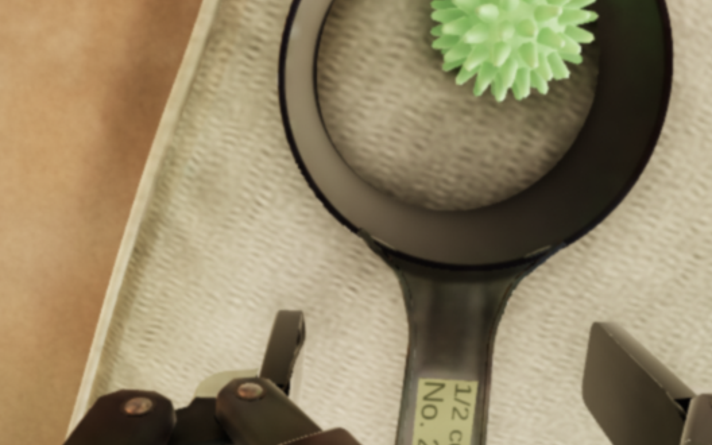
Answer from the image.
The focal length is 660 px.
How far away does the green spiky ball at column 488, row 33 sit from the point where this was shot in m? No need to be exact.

approximately 0.15 m

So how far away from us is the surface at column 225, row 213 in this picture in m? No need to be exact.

approximately 0.19 m

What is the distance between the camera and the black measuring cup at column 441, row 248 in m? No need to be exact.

approximately 0.16 m

